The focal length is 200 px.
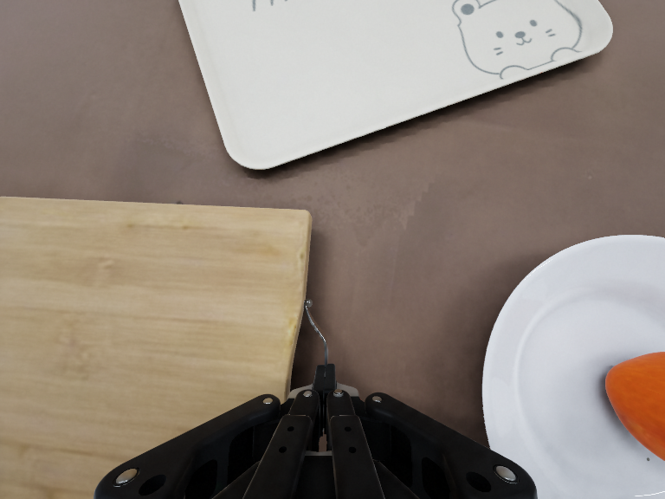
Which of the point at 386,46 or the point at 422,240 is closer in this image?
the point at 422,240

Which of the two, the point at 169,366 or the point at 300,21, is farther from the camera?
the point at 300,21

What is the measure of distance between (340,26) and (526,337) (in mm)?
330

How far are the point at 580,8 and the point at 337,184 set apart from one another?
0.299 m

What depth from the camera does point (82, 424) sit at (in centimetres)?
13.8

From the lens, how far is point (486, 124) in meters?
0.193

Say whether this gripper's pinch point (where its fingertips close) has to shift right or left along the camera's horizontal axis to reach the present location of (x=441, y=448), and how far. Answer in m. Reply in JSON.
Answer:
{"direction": "right", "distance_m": 0.042}

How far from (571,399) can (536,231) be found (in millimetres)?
130

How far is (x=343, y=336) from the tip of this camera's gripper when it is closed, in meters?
0.034

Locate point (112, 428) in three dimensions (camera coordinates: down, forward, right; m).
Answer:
(0.120, 0.137, -0.148)

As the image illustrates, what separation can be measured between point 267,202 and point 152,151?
4.90 inches

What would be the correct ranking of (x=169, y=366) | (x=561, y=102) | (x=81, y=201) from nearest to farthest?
(x=169, y=366) → (x=81, y=201) → (x=561, y=102)

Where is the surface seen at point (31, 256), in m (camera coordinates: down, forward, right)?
(0.006, 0.158, -0.234)

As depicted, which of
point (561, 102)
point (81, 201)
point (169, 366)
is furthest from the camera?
point (561, 102)

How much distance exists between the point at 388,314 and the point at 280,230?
11.1 cm

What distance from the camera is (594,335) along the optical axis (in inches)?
6.23

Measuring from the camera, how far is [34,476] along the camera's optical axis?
135 millimetres

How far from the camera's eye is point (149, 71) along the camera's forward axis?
0.682ft

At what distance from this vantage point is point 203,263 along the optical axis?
0.150 metres

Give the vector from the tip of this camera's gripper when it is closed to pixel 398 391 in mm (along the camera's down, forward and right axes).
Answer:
(20, 17, 57)

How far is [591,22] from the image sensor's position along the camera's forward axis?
0.197 metres

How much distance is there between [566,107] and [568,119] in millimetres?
12

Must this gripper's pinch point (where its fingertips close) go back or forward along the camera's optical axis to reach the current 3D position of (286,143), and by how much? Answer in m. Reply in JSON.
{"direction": "forward", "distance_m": 0.046}

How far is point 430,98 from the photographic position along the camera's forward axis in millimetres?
194

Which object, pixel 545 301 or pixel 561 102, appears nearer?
pixel 545 301

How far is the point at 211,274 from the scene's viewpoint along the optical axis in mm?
148

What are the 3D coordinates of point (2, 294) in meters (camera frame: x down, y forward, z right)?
(0.035, 0.155, -0.251)
